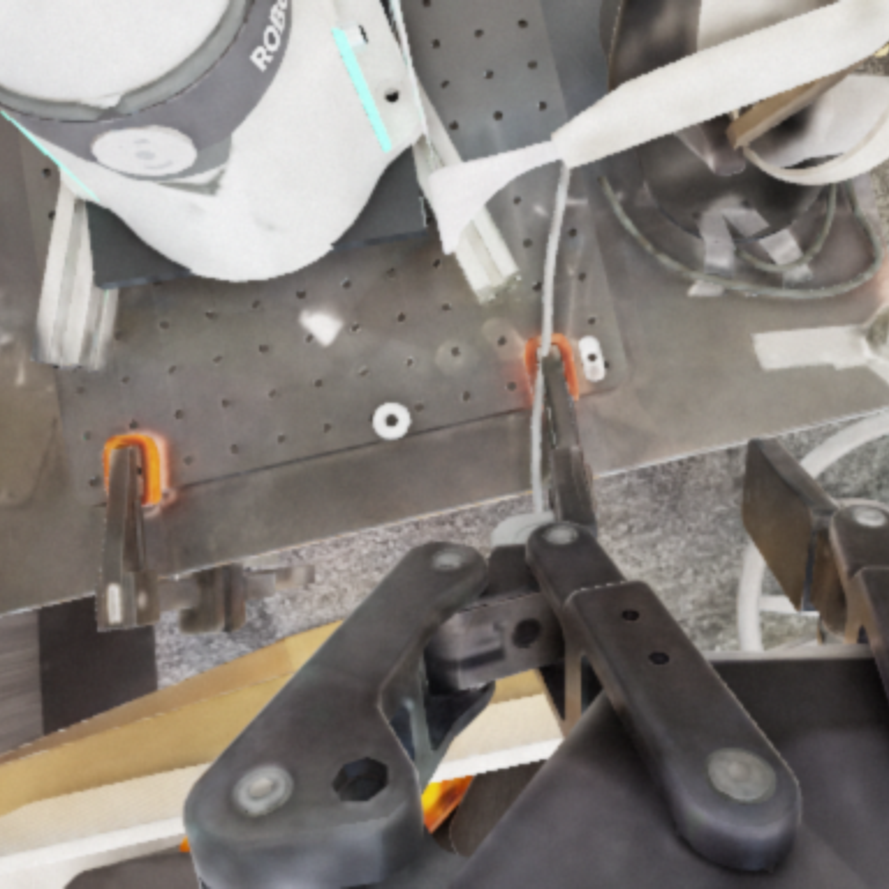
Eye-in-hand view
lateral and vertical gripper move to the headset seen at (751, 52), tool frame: 4 cm to the right / 10 cm up
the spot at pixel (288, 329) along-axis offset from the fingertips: 26 cm
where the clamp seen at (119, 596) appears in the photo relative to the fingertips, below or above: Below
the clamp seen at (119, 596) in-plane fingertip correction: 22 cm to the left / 14 cm down
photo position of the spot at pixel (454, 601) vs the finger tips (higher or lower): Lower
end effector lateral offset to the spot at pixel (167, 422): 22 cm to the left
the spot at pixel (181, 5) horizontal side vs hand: Left
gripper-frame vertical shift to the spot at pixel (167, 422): 7 cm down
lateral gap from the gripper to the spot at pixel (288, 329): 15 cm to the left
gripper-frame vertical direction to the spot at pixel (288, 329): Down
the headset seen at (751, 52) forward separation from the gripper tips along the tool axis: 11 cm
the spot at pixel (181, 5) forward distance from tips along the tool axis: 13 cm
